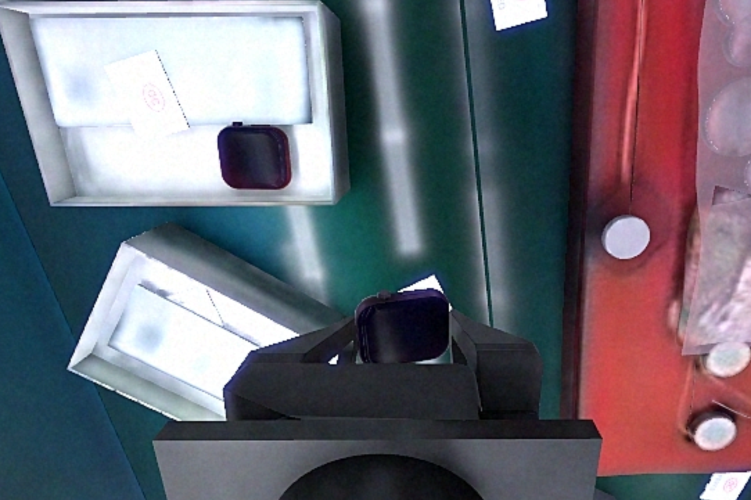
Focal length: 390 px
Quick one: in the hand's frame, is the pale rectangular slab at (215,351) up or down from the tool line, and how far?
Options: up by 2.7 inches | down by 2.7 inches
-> down by 2.7 inches
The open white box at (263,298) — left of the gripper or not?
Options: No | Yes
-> Yes
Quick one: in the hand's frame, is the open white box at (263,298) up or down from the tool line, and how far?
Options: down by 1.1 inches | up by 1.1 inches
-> down by 1.1 inches
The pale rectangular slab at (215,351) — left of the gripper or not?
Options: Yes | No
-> Yes
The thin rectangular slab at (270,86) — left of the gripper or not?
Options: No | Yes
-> Yes
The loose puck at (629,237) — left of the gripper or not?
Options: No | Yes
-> No
